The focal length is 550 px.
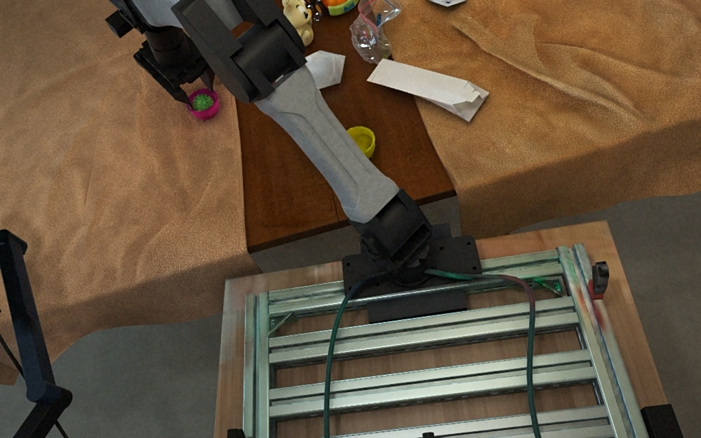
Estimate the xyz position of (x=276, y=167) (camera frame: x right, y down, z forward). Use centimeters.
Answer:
(-12.8, -8.9, 94.0)

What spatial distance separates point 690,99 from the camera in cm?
81.8

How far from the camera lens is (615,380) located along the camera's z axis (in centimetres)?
68.7

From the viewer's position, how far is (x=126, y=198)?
0.96 m

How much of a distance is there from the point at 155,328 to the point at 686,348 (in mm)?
1470

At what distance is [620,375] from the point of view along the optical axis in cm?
67.8

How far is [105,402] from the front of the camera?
5.196 ft

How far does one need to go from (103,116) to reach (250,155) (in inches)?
13.71

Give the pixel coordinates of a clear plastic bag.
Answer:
(372,42)

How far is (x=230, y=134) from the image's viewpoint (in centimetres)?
99.1

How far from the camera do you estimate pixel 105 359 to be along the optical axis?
65.07 inches

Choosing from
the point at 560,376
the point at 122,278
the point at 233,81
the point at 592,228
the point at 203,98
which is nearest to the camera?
the point at 233,81

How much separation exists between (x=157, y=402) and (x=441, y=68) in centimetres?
121.3

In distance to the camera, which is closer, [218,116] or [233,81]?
[233,81]

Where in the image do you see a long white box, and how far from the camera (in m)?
[390, 71], 0.944 m

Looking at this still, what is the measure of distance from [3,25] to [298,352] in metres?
1.16

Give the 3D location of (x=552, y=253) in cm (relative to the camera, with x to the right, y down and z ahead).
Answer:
(28.6, 4.9, 77.4)

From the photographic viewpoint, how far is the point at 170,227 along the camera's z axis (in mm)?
913

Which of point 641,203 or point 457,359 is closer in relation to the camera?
point 457,359
